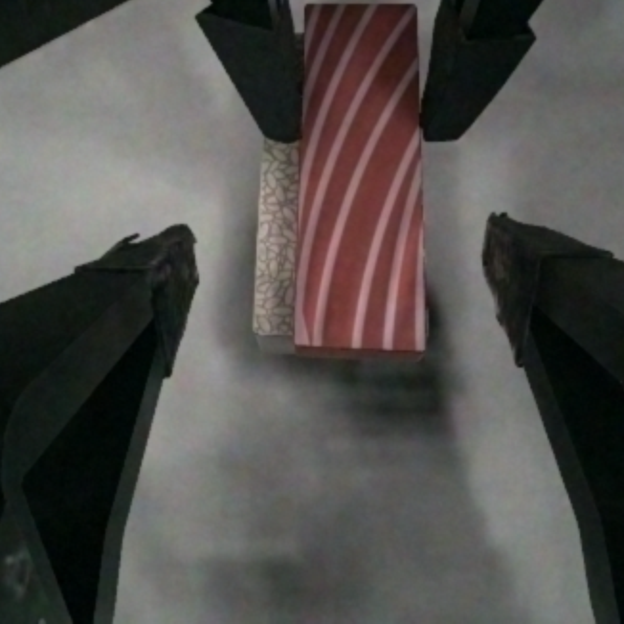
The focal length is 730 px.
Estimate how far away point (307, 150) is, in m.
0.146
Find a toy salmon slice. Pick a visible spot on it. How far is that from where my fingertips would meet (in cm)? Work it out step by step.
Where the fingertips would meet: pixel (337, 230), depth ≈ 14.8 cm
Toy salmon slice: pixel (368, 211), depth ≈ 14.2 cm
Ahead = object depth − fingertip depth = 14.2 − 14.8 = -0.6 cm
Right of the fingertips ≈ 0.6 cm
Down from the fingertips ≈ -0.4 cm
Total distance = √(ahead² + right² + down²) = √((-0.6)² + 0.6² + (-0.4)²) = 0.9 cm
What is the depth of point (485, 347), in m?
0.169
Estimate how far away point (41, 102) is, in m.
0.191
